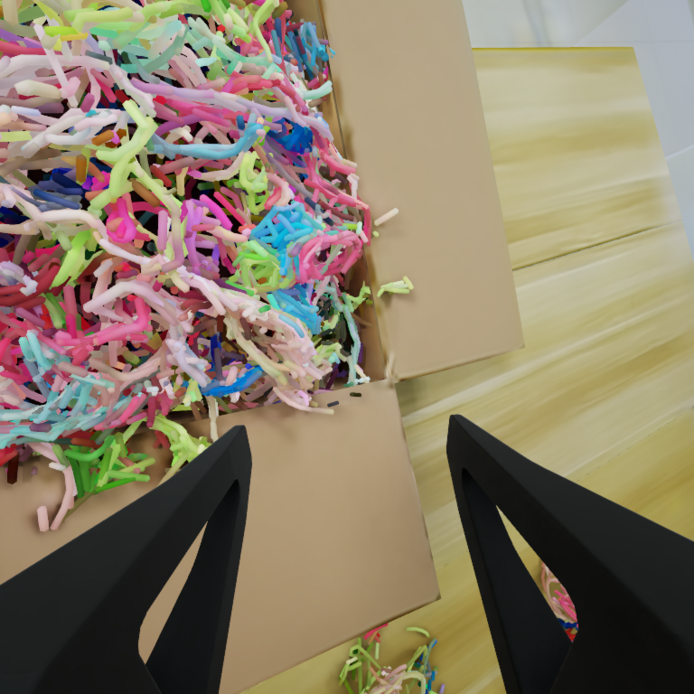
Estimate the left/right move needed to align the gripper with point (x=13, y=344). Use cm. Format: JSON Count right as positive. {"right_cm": -20.9}
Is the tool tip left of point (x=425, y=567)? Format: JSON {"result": true}
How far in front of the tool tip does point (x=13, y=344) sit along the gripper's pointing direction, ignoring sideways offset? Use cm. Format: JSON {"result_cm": 14.7}
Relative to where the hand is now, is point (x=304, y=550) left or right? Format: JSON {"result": "left"}
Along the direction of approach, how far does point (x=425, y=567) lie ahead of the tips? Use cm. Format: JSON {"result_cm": 14.4}
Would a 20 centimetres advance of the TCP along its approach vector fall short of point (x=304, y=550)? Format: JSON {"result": false}
